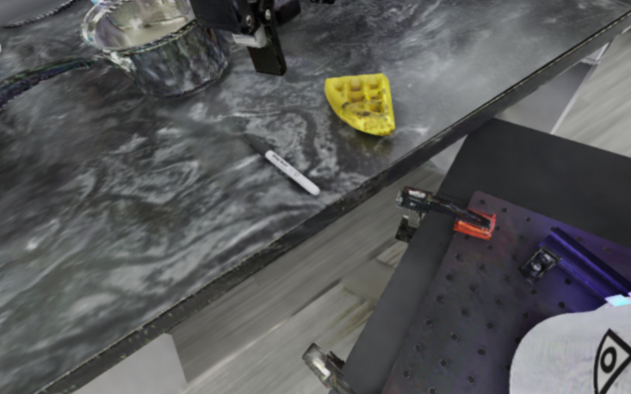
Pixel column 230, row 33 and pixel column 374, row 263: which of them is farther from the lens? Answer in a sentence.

Pixel column 374, row 263 is farther.

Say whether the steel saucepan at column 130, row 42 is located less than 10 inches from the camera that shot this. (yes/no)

no

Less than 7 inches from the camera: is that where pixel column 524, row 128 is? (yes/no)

no

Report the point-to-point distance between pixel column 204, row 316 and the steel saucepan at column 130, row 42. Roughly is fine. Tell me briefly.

Approximately 47 inches.

